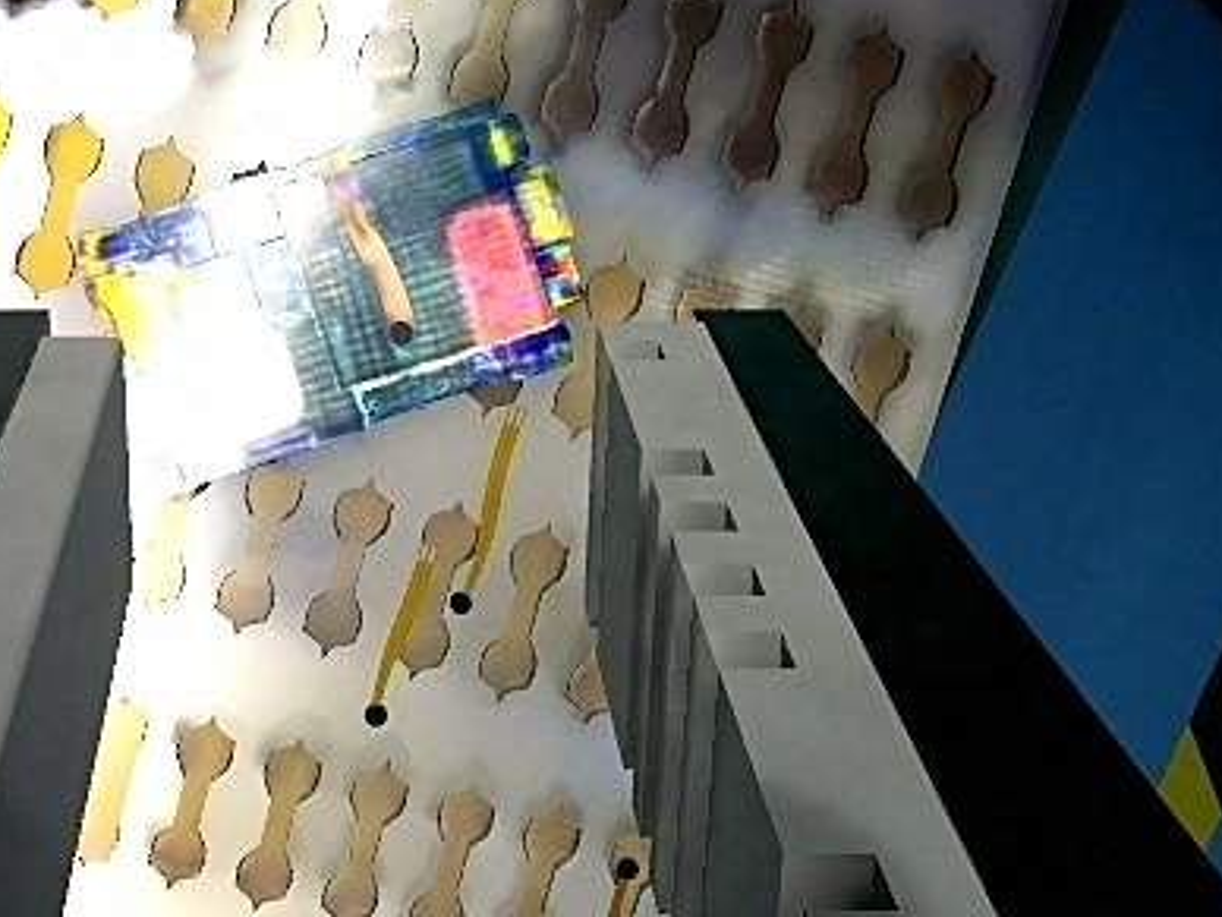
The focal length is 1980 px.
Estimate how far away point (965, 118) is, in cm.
32.0
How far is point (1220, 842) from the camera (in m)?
1.165
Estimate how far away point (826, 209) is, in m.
0.320
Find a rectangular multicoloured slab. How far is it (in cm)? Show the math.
Position in the image: (218, 310)
Opposite edges: (297, 164), (381, 418)
Apparent size = sqrt((381 - 297)^2 + (418 - 164)^2) = 268 px
Physical size ≈ 4.3 cm
Distance = focal length * physical size / apparent size = 1980 * 4.3 / 268 = 31.8 cm
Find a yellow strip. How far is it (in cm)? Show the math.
Position in the image: (426, 562)
Opposite edges: (372, 727), (428, 545)
Apparent size = sqrt((428 - 372)^2 + (727 - 545)^2) = 190 px
Physical size ≈ 3.2 cm
Distance = focal length * physical size / apparent size = 1980 * 3.2 / 190 = 33.3 cm
